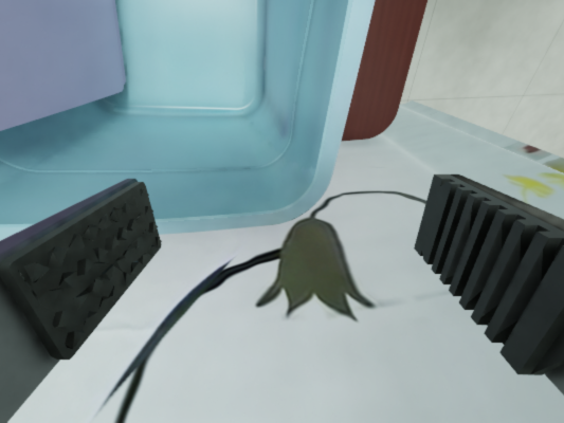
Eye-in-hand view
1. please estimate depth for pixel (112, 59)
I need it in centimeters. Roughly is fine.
about 27 cm
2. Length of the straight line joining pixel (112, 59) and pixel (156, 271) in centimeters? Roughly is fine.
about 25 cm
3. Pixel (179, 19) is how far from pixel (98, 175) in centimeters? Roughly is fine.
about 21 cm
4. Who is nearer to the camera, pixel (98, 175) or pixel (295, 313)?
pixel (295, 313)
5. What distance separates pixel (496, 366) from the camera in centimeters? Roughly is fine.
about 14 cm
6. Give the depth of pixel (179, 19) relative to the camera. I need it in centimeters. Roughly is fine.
about 28 cm
